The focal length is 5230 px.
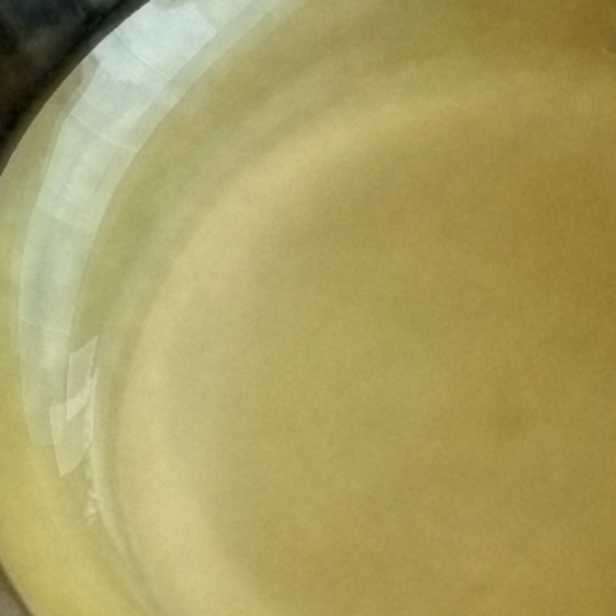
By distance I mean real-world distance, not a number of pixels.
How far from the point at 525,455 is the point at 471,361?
0.02 metres

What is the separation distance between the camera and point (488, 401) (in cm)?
81.5

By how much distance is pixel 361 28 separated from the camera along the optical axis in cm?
83.9

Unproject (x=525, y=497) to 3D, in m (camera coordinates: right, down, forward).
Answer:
(0.033, 0.029, 0.806)

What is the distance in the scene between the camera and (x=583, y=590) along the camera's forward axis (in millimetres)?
797

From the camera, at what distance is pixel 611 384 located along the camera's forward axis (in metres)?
0.82

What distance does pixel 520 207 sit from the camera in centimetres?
83.1

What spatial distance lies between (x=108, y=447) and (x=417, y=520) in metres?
0.05

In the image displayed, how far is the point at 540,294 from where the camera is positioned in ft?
2.70

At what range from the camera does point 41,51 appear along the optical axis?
2.667ft

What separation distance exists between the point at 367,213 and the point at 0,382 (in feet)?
0.23

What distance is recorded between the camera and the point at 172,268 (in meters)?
0.82

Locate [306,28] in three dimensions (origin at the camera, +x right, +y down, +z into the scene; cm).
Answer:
(0.0, -4.5, 83.7)

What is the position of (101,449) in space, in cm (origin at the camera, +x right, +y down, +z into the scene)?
(-3.2, 2.2, 80.7)

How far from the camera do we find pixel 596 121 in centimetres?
83.7
